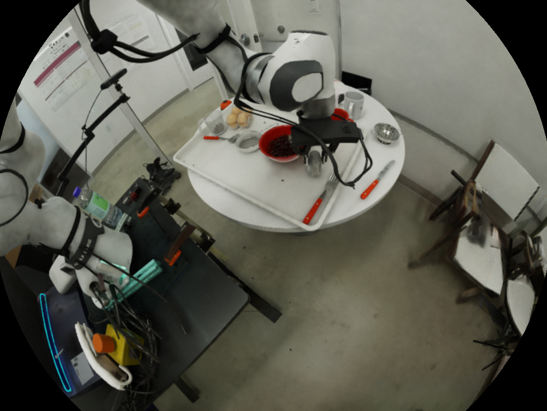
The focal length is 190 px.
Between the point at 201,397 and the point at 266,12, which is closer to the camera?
the point at 201,397

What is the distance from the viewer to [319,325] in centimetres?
94.1

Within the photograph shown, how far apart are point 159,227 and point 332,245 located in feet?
3.31

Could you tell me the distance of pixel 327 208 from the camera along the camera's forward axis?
0.48m

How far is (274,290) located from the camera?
3.583 ft

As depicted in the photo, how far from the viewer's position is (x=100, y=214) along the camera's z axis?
42.4 cm

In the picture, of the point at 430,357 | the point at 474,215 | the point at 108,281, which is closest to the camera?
the point at 108,281

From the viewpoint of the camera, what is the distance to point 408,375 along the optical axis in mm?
631

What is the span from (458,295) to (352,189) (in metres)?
1.24

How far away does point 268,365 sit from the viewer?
2.801 feet

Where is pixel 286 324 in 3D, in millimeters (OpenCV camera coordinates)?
(73, 685, 977)

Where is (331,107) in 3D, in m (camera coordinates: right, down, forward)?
(0.117, -0.198, 0.344)

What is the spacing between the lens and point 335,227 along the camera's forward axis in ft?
4.04

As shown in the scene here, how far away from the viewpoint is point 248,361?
880mm

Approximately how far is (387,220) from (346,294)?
577 mm

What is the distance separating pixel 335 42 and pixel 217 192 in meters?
1.09

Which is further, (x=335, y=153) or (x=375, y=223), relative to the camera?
(x=375, y=223)
